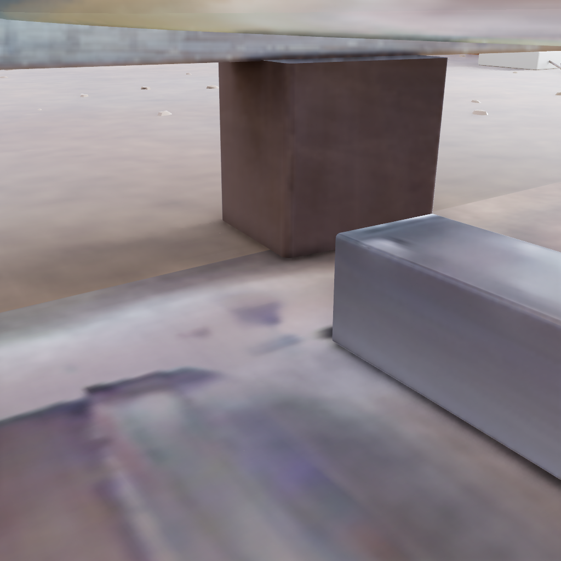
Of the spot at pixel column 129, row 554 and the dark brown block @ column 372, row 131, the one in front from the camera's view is the spot at pixel column 129, row 554.
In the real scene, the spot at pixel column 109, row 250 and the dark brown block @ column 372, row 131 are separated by 5.4 inches, point to point.
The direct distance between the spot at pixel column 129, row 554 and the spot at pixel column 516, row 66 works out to 53.0 inches.
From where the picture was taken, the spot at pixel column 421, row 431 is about 7.3 inches away.
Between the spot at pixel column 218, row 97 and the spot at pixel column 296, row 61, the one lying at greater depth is the spot at pixel column 218, row 97.
